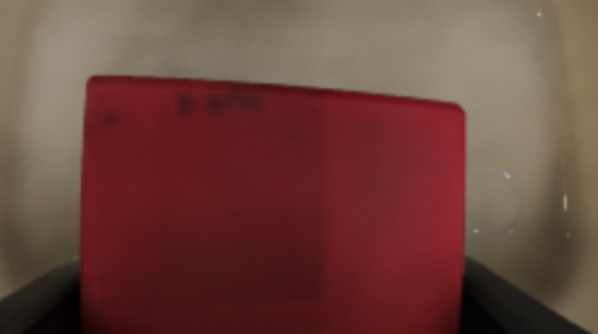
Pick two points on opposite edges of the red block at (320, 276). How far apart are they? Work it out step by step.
Actual size ≈ 4.8 cm
Opposite edges: (81, 268), (461, 281)
Apparent size = sqrt((461 - 81)^2 + (281 - 268)^2) = 380 px
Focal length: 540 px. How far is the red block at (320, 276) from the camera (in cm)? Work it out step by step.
Depth = focal length * actual size / apparent size = 540 * 4.8 / 380 = 6.8 cm
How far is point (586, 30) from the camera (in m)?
0.246
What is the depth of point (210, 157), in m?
0.063
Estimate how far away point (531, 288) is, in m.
0.267
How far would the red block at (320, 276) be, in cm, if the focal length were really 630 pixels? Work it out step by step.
Depth = focal length * actual size / apparent size = 630 * 4.8 / 380 = 8.0 cm
